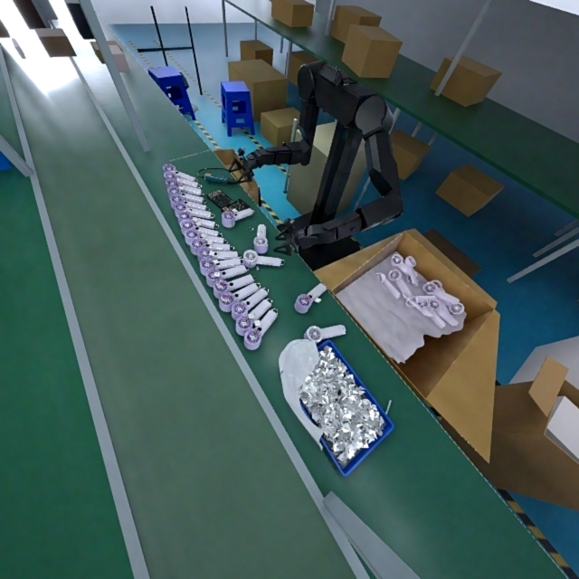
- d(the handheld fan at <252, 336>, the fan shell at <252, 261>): 13.6 inches
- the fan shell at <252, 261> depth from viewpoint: 39.5 inches
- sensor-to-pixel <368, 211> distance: 33.7 inches
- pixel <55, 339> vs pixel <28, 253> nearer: pixel <55, 339>
